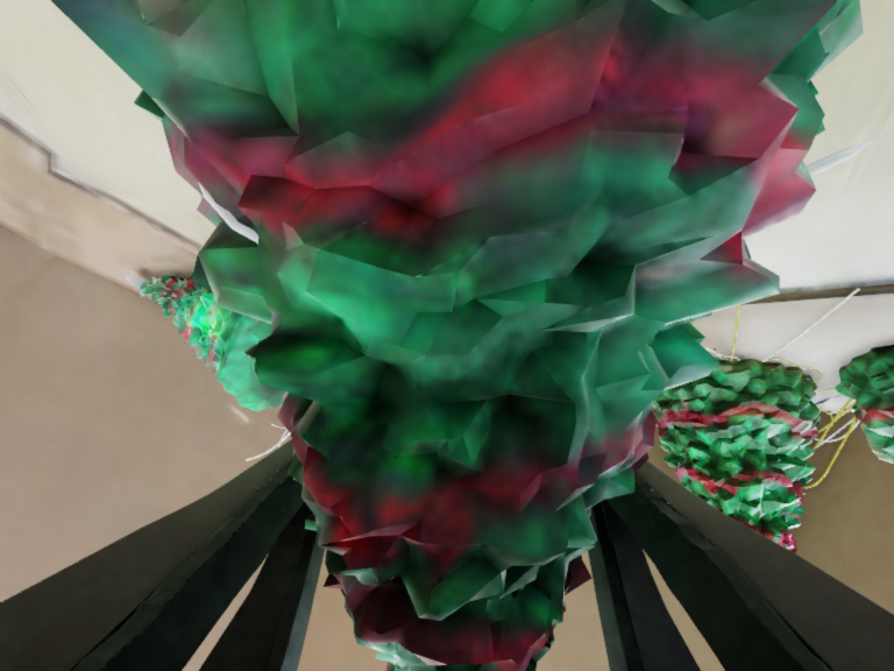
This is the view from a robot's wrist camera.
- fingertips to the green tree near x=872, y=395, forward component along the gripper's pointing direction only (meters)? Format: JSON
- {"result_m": 0.106}
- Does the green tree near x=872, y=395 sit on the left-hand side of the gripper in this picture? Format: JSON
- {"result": false}
